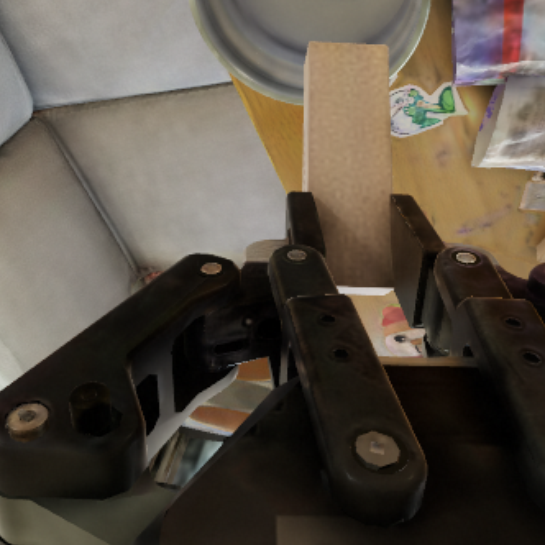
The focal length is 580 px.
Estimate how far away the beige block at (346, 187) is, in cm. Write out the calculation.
Physical size ~ 7.6 cm
Edge pixels: (345, 43), (348, 293)
Size in pixels = sqrt((348 - 345)**2 + (293 - 43)**2) = 250 px
Distance from the camera = focal length * physical size / size in pixels = 580 * 7.6 / 250 = 17.6 cm
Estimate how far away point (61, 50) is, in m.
1.13
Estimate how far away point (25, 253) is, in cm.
120.7
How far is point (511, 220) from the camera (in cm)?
42.7
